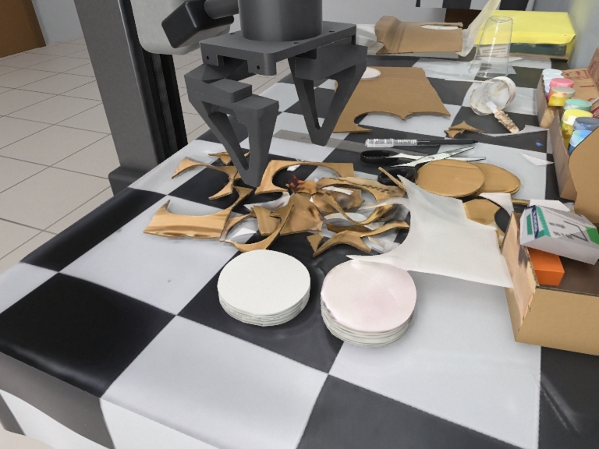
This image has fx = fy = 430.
The white disc near (289, 284) appears at a camera distance of 34.1 cm.
The point at (458, 414) has a depth from the camera of 26.6 cm.
The distance of the white box near (555, 234) from the white disc near (289, 284) is about 19.5 cm.
Measured from the camera, the point at (87, 159) is 156.7 cm away.
Between the curved cardboard offcut near (189, 163) and the flat cardboard scrap near (299, 223), the one closer to the camera is the flat cardboard scrap.
The depth of the white box near (555, 234) is 30.5 cm.
The estimated distance from the flat cardboard scrap near (299, 223) to the curved cardboard offcut near (189, 163) is 18.9 cm.
Comparing how far the point at (215, 25) and the point at (574, 390) are from the camera, the farther is the point at (215, 25).
